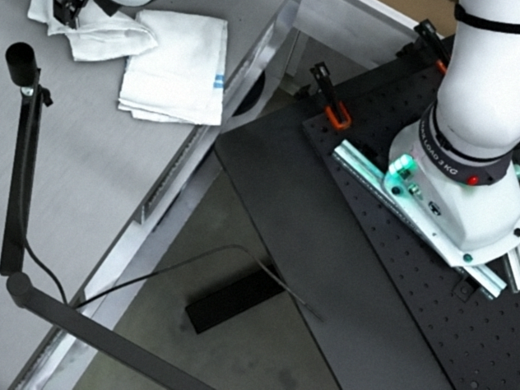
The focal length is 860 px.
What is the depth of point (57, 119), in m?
1.358
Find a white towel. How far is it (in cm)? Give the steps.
Position in the image: (156, 86)
Edges: (125, 63), (224, 71)
Span in pixels = sqrt((224 - 125)^2 + (71 - 63)^2) = 99 px
Actual span: about 16.0 cm
Distance = focal length * actual span / span in pixels = 860 * 16.0 / 99 = 139.0 cm
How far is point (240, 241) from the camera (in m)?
2.228
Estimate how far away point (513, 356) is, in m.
1.174
